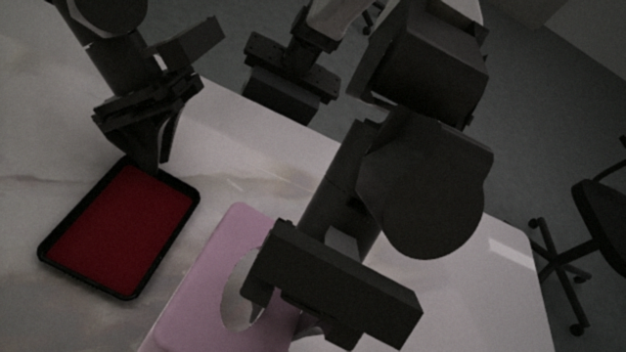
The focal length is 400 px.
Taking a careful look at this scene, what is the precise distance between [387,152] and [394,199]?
3.9 centimetres

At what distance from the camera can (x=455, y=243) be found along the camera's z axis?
0.22m

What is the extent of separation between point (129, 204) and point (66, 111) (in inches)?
6.07

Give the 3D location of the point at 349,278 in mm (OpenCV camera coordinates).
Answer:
(19, 53, 209)

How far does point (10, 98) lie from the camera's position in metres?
0.49

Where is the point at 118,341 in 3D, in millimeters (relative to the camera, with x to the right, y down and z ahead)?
(-193, 165, 403)

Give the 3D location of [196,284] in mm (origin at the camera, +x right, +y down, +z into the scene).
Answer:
(-97, 90, 337)

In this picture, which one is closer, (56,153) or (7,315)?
(7,315)

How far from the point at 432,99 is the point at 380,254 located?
0.41 meters

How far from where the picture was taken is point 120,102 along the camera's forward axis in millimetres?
417

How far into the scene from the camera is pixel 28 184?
447 mm

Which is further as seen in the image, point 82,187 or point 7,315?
point 82,187

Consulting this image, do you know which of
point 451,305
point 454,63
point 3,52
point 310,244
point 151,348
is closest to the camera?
point 310,244

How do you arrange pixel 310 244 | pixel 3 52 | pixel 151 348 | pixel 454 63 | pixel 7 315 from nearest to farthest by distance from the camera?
1. pixel 310 244
2. pixel 454 63
3. pixel 151 348
4. pixel 7 315
5. pixel 3 52

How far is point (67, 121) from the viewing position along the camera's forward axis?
0.51m

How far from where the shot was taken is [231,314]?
0.47 metres

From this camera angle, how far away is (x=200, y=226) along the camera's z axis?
51.5 cm

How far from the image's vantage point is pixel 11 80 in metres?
0.51

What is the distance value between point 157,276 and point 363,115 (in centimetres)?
180.3

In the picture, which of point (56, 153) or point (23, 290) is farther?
point (56, 153)

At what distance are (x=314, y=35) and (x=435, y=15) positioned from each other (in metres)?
0.42

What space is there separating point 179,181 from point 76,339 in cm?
20.6

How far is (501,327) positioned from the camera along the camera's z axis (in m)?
0.67
